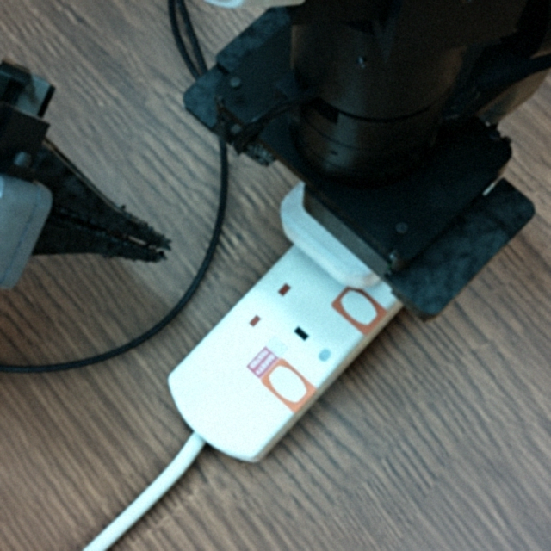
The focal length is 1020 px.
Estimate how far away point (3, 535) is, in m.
0.534
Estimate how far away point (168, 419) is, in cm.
54.3
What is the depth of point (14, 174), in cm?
37.5
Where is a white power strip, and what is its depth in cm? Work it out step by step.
Pixel: (224, 394)
Endpoints: (235, 306), (325, 389)
Apparent size = sqrt((325 - 235)**2 + (389 - 306)**2) = 122 px
Real size ~ 6.3 cm
Distance from the camera = focal length * real size / apparent size = 1020 * 6.3 / 122 = 52.7 cm
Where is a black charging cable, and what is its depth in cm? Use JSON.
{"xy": [223, 201], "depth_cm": 56.8}
